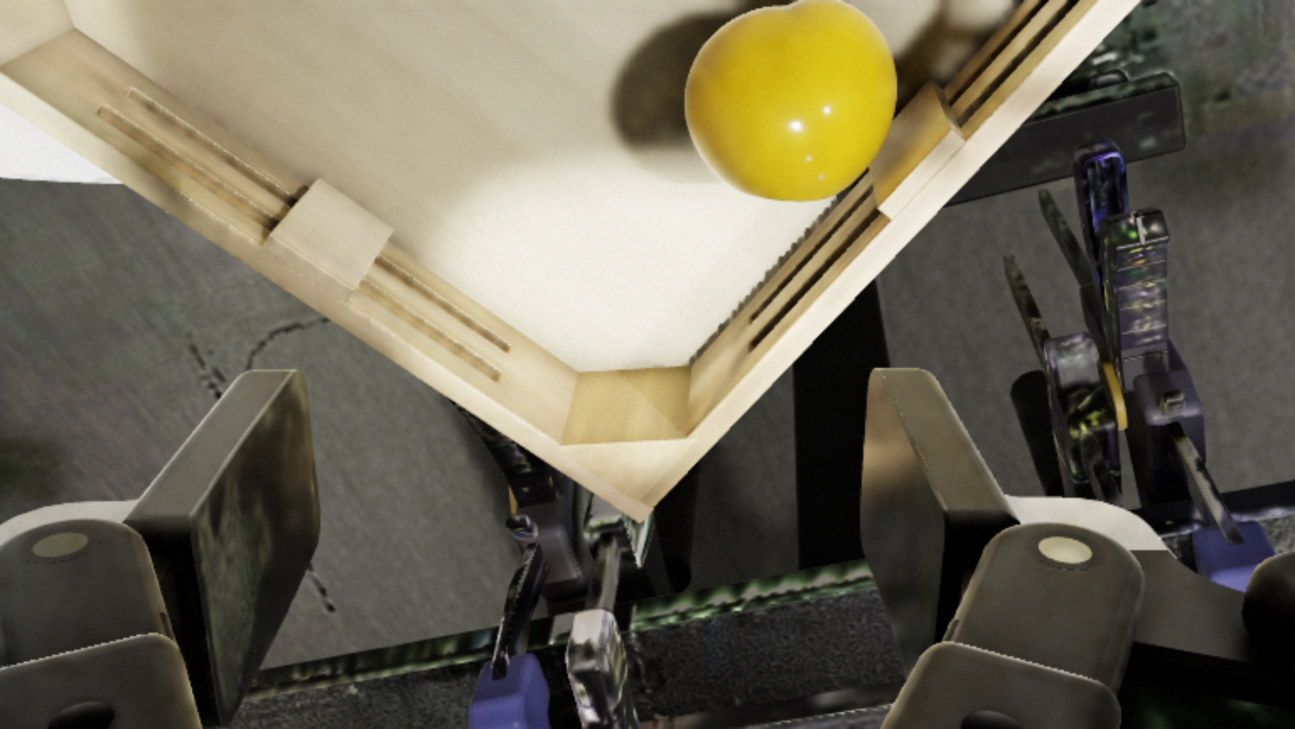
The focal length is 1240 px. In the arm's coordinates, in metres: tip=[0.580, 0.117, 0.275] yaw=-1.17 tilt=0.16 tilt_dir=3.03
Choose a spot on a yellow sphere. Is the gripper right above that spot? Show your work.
Yellow sphere: pixel (832, 100)
Where the gripper would land: above the image
Error right in the image ≈ 0.041 m
Error up in the image ≈ -0.025 m
Image right, in the arm's axes = (cos(yaw), sin(yaw)) = (cos(-1.17), sin(-1.17)) = (0.390, -0.921)
Image up, in the arm's axes = (-sin(yaw), cos(yaw)) = (0.921, 0.390)
Move = error right × image right + error up × image up = 0.041 × (0.390, -0.921) + (-0.025) × (0.921, 0.390) = (-0.007, -0.048) m
New position = tip + move = (0.580, 0.117) + (-0.007, -0.048) = (0.573, 0.069) m
Length of the move = √((-0.007)² + (-0.048)²) = 0.049 m
Lined up (within 0.02 m)? 0.049 ≥ 0.02, so no
